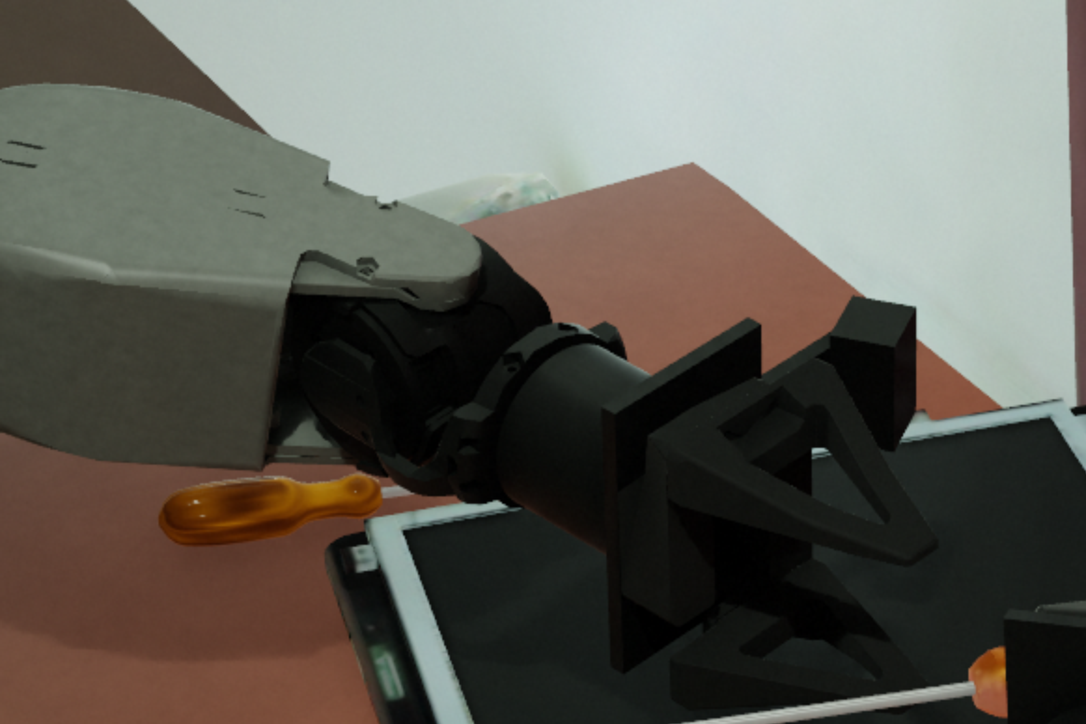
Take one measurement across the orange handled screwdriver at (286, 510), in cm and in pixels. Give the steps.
Real span ~ 2.2 cm
Edge pixels: (282, 475), (289, 534)
Apparent span = sqrt((289 - 282)**2 + (534 - 475)**2) = 59 px
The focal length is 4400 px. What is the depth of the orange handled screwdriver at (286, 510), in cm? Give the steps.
Distance = focal length * real span / apparent span = 4400 * 2.2 / 59 = 164.1 cm
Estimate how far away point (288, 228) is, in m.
1.419
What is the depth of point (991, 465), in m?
1.633
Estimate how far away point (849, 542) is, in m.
1.314
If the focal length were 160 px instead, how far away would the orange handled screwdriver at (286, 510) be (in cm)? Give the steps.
Distance = focal length * real span / apparent span = 160 * 2.2 / 59 = 6.0 cm
